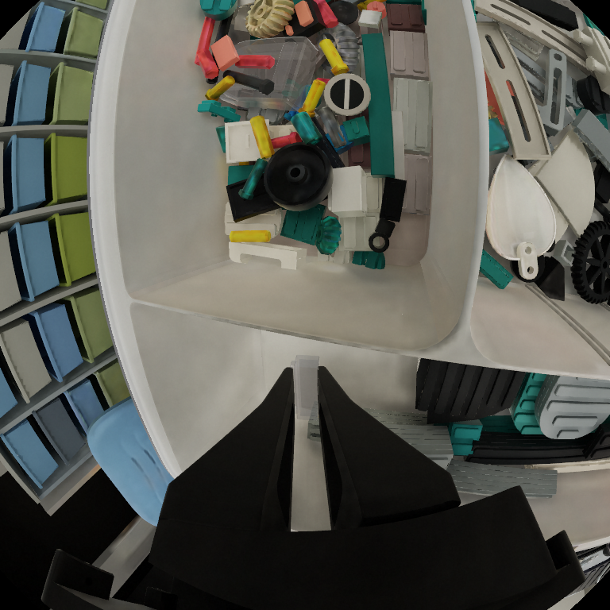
left/right + up/down from the tool axis to the teal fluted disc at (324, 237)
0.7 cm to the right and 5.6 cm up
Is it a move to the right to line the TCP up with the long teal bar at (377, 90)? Yes or no?
yes
depth of the long teal bar at (377, 90)
~7.8 cm
If we only count the gripper's forward direction, how far is the teal fluted disc at (324, 237) from the fingertips?
~1.3 cm
Looking through the wrist camera, do I go up or down to face the white brick at (347, 201) head-on?
up
Which direction and how far sideways to align the fingertips with the white brick at (347, 201)?
1.4 cm to the right
